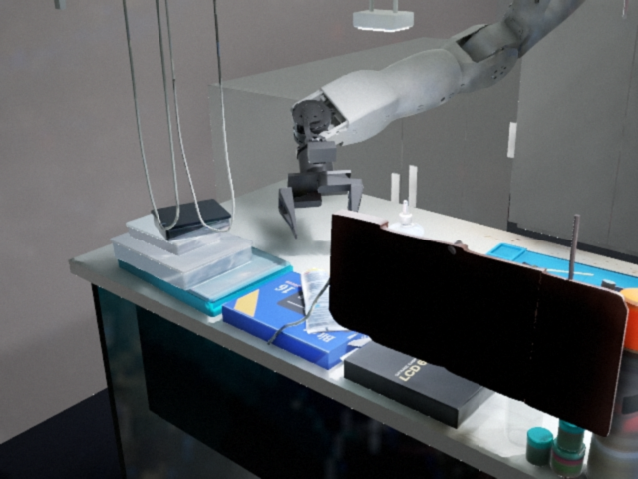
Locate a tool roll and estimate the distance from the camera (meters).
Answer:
(491, 312), 0.766 meters

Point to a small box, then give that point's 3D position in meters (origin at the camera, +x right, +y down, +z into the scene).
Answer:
(146, 224), at (-0.285, -0.025, 1.227)

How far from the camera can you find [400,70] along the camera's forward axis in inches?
52.77

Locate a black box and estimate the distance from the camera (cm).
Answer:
[486,396], 90.3 cm

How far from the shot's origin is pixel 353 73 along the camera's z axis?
4.311ft

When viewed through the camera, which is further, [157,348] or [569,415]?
[157,348]

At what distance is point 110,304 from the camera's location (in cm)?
135.3

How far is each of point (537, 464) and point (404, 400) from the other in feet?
0.57

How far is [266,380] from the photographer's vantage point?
3.933 feet

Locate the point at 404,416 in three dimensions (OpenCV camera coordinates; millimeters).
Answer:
(101, 211, 885)

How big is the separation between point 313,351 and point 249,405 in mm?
318

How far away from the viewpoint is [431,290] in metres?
0.81

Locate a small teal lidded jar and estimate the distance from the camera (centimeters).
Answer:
(564, 470), 77.7 centimeters

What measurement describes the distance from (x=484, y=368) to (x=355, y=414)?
1.096ft

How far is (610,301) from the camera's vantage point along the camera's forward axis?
0.68m

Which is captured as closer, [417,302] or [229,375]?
[417,302]

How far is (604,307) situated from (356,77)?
0.74 meters

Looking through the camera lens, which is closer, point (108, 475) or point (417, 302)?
point (417, 302)

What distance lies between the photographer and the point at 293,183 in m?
1.21

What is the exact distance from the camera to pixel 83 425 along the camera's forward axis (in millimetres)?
2115

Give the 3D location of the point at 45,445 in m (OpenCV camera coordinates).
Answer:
(-0.750, 0.564, 2.037)
